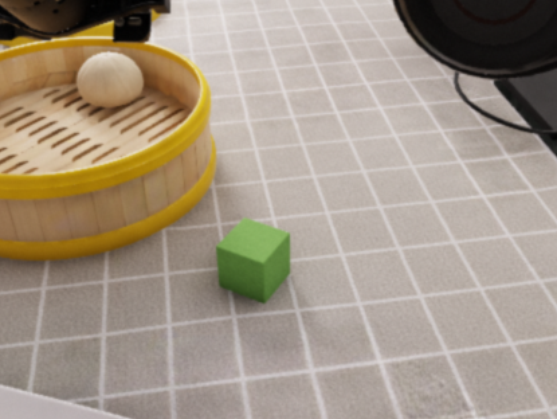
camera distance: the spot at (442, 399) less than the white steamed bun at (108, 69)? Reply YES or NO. YES
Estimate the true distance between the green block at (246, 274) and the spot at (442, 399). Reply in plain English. The vector from the green block at (246, 274) to the spot at (442, 399) has a length of 135 millimetres.
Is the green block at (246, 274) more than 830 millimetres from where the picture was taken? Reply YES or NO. NO
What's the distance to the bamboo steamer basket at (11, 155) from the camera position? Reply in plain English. The range from the camera to the bamboo steamer basket at (11, 155) is 551 millimetres.
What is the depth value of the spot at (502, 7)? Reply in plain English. Relative to the camera, the spot at (502, 7) sits at a depth of 205 millimetres.
